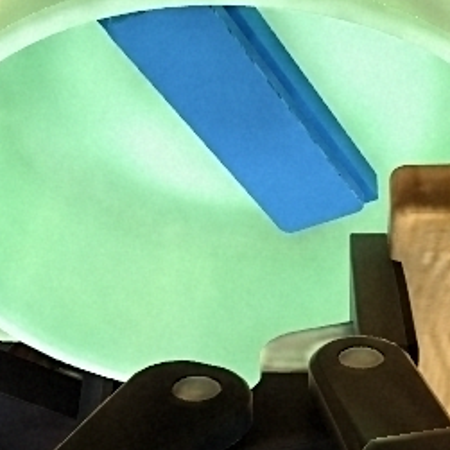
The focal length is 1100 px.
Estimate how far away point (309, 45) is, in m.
0.281
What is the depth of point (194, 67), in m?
0.267
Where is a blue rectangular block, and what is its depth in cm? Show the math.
Position in the image: (230, 77)
Edge pixels: (201, 141), (293, 59)
Size in pixels = sqrt((293 - 201)**2 + (141 - 59)**2) = 123 px
Actual size ~ 3.2 cm
Depth = focal length * actual size / size in pixels = 1100 * 3.2 / 123 = 28.6 cm
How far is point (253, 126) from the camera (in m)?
0.284
